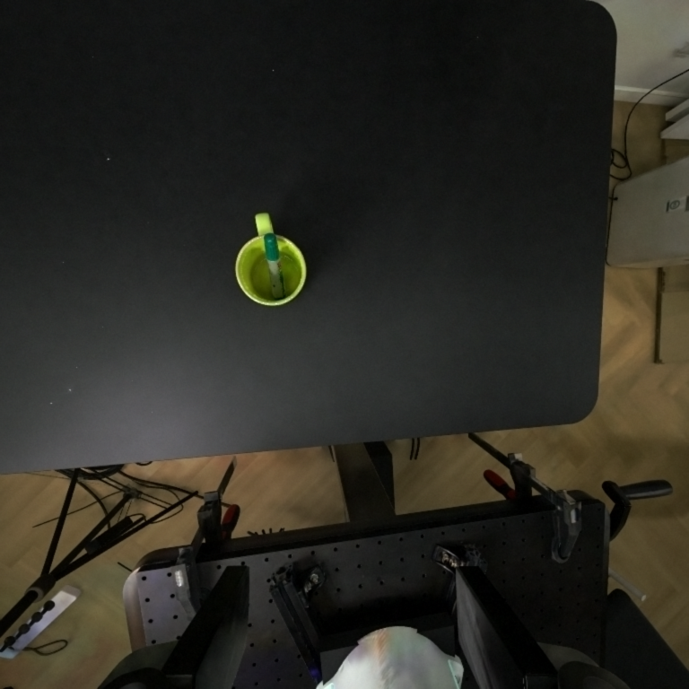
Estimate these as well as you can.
Which is farther away in this picture, pixel <419, 318> or pixel <96, 469>?
Answer: Pixel <96, 469>
Let me know the depth of pixel <470, 13>.
Answer: Approximately 48.9 cm
From pixel <258, 129>, how far is pixel <470, 13>?
Answer: Approximately 36.9 cm
Could you estimate how far pixel <225, 388> is from the camera?
Answer: Approximately 50.1 cm
Distance from pixel <255, 106> to pixel <419, 318>?
Answer: Approximately 39.6 cm
Depth reading at pixel <531, 161>?
Answer: Approximately 52.6 cm
Find the depth of pixel <255, 106>.
Answer: Approximately 46.4 cm
Find the depth of pixel <258, 129>.
Answer: Approximately 46.8 cm
